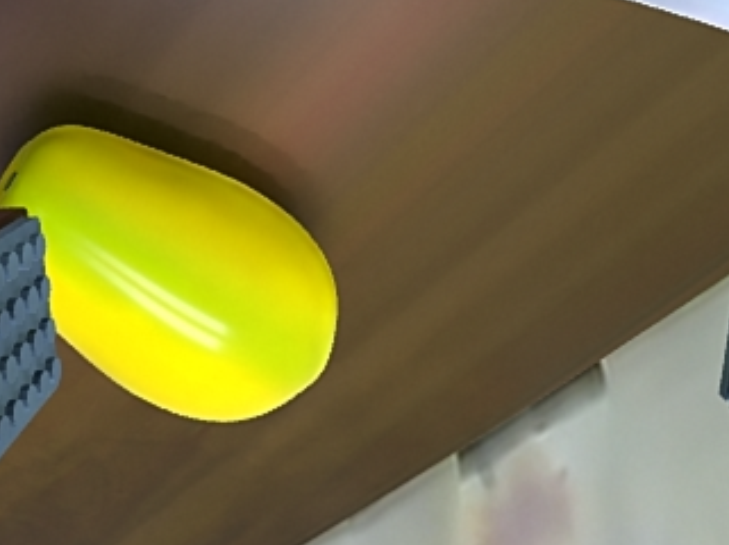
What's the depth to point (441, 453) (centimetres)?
39.9
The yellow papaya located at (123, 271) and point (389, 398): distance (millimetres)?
174
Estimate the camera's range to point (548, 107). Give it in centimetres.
26.4
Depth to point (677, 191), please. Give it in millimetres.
298
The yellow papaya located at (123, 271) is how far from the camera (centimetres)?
21.1
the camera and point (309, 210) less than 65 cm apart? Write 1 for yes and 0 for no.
1
